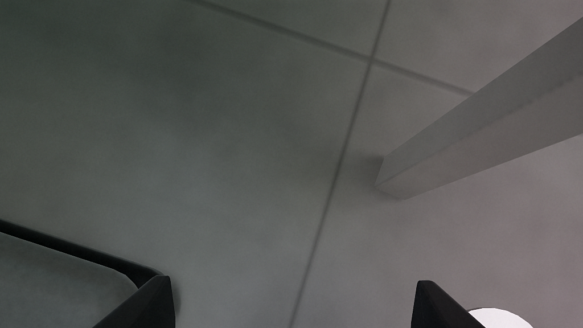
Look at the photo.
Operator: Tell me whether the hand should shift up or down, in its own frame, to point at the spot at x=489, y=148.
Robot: down
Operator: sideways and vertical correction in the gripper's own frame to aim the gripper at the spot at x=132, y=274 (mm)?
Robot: 147mm left, 256mm down
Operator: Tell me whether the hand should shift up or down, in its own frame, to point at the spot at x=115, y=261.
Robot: down
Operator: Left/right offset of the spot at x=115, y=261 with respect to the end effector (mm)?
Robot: 165mm left
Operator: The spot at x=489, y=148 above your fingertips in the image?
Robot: yes
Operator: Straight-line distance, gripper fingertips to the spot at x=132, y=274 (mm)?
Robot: 422mm
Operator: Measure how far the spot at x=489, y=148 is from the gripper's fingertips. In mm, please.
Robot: 312mm
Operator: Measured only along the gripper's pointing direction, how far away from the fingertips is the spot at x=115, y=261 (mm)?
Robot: 313mm
